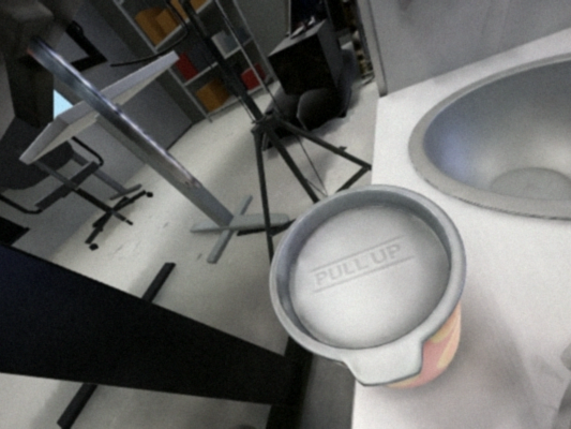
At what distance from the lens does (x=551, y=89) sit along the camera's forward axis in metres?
0.157

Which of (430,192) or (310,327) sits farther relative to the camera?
(430,192)

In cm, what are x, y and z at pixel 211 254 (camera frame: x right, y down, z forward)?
(-31.2, 17.6, 99.5)

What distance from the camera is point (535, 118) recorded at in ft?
0.553

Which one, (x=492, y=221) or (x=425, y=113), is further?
(x=425, y=113)

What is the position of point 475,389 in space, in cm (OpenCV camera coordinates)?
(7.1, 6.5, 7.5)

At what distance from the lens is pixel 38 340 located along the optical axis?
20.3 cm

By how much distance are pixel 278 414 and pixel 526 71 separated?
65.3 cm

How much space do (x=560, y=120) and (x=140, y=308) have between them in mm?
440

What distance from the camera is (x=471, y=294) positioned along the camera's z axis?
9.3 centimetres

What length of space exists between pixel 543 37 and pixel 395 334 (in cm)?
30.4

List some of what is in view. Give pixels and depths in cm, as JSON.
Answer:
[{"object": "sink bowl", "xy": [559, 154], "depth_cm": 15.8}]

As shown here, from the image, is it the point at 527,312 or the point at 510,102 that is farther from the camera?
the point at 510,102

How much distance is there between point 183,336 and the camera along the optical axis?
11.68 inches

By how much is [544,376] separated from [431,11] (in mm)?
277

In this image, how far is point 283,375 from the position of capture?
1.443 ft

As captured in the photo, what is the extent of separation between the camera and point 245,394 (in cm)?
36.3

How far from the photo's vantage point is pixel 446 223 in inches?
2.44
